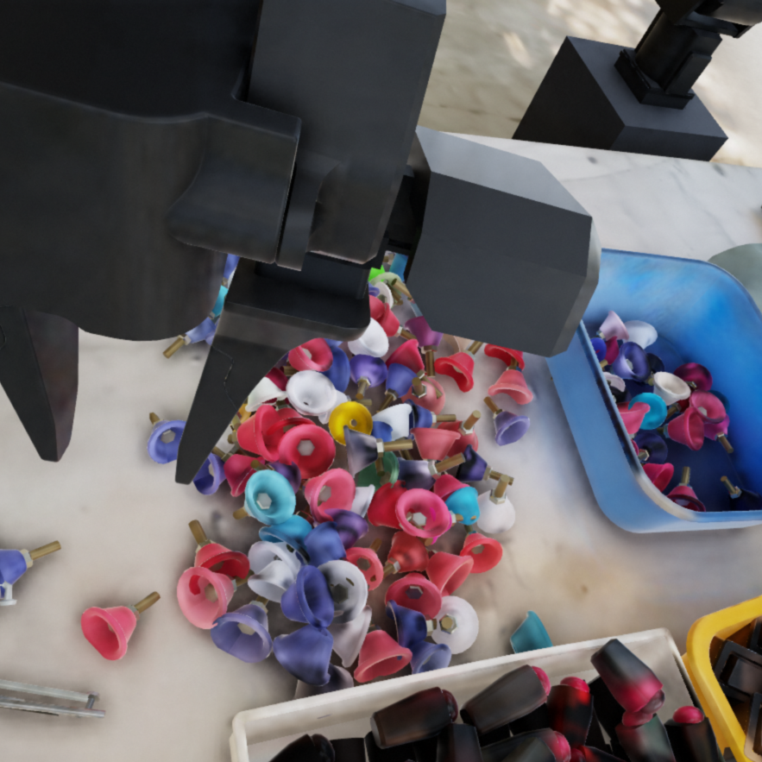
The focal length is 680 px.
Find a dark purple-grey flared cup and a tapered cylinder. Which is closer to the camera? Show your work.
Dark purple-grey flared cup: pixel (412, 479), depth ~ 33.3 cm
Tapered cylinder: pixel (628, 670), depth ~ 27.9 cm
Comparison: 27.9 < 33.3
Closer: tapered cylinder
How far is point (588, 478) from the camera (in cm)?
38.9
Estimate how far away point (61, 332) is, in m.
0.167
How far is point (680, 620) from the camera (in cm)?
36.5
